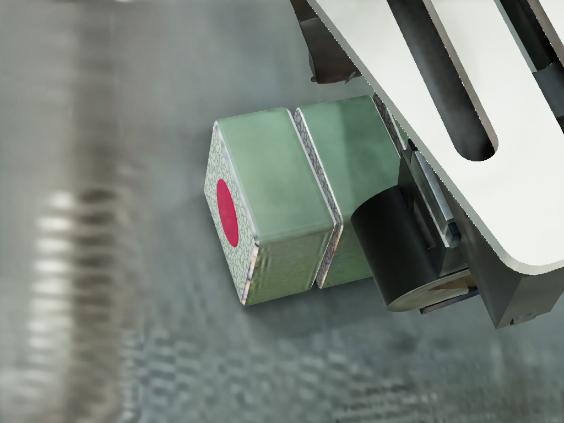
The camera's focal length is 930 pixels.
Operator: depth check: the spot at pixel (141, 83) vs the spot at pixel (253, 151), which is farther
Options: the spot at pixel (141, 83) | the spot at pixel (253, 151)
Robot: the spot at pixel (141, 83)
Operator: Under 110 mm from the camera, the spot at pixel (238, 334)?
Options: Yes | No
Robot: No
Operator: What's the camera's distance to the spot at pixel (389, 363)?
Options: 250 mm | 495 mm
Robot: 250 mm
